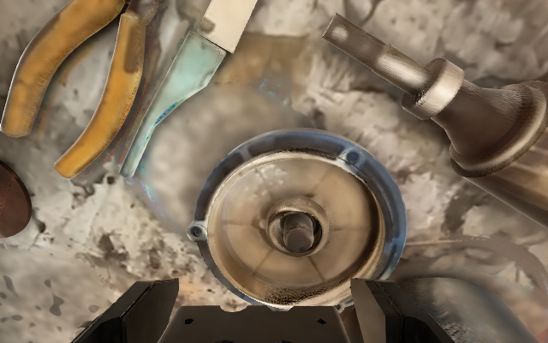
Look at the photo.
In the gripper frame, the knife at (216, 28)'s up/down displacement from the approach line is 0.121 m up.
The gap between the jaw tips and the yellow handled pliers at (34, 70) is about 0.151 m.
The side-to-side move that centers the gripper on the knife at (216, 28) is 0.024 m to the left.
The distance from the fingertips to the surface at (275, 42) is 0.117 m.
The approach depth from the fingertips to the knife at (216, 28) is about 0.008 m.
Compared with the fingertips, the surface at (1, 9) sits off to the side by 0.132 m to the left.
Measured at the fingertips, my distance to the surface at (265, 231) is 0.039 m.
In the pointing direction, the distance still to close between the jaws and the surface at (1, 9) is 0.016 m.
